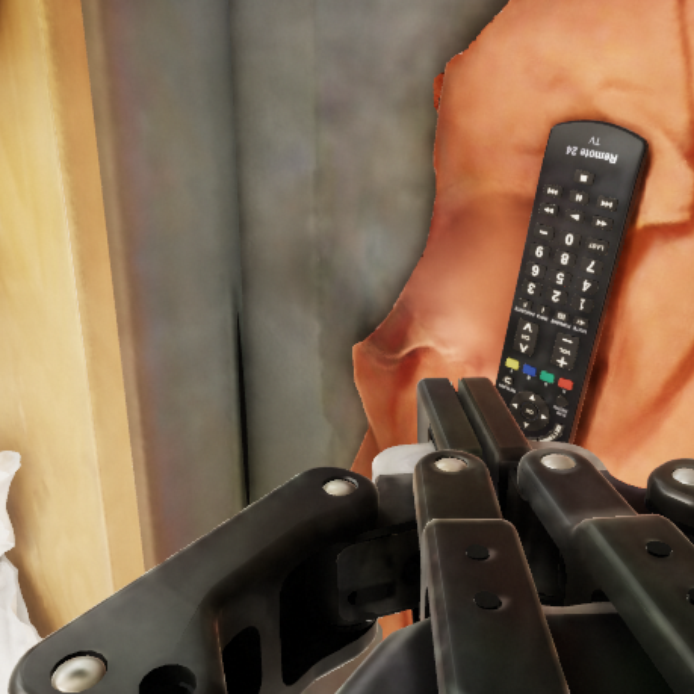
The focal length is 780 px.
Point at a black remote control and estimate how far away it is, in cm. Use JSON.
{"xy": [549, 334], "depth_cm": 42.5}
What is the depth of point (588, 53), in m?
0.38
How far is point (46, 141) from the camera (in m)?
0.34
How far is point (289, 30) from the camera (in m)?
0.51
